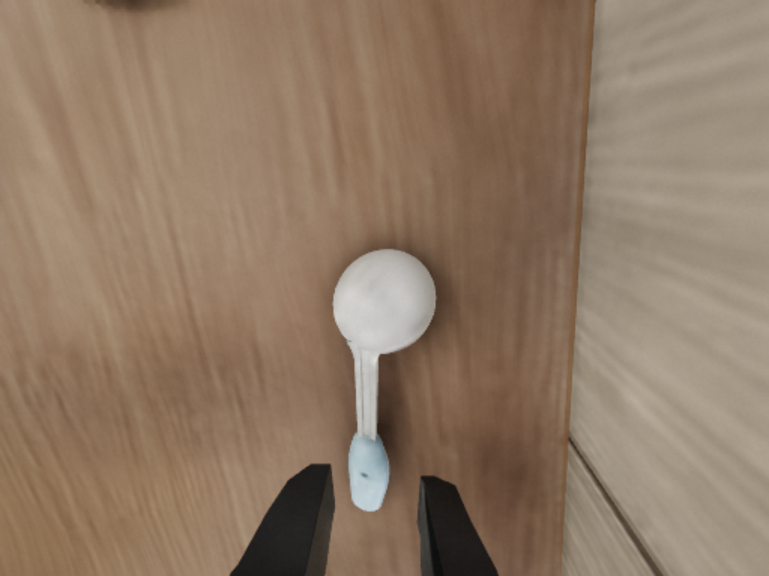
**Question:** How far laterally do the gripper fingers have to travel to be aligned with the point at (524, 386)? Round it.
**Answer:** 7 cm to the right.

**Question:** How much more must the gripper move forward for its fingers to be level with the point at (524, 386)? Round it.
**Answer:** About 4 cm.

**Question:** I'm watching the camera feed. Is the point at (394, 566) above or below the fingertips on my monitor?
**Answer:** Below.

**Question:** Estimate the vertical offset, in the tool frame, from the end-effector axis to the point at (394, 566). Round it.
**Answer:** 10 cm down.

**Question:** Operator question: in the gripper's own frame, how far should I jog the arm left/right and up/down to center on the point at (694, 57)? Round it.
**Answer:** 8 cm to the right, then 13 cm up.

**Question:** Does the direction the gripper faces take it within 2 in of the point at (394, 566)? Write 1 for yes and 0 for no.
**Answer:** 0

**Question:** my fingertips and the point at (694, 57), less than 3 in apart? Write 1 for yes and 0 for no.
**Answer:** 0

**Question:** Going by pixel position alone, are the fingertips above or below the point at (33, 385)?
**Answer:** Below.

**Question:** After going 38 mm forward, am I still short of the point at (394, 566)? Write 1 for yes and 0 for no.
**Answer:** 0

